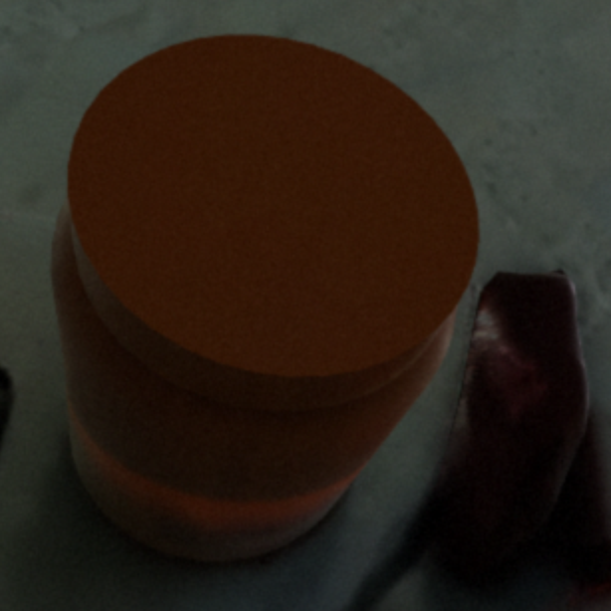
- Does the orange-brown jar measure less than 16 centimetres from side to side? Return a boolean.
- True
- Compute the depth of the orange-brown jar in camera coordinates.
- It's roughly 16.0 centimetres from the lens.
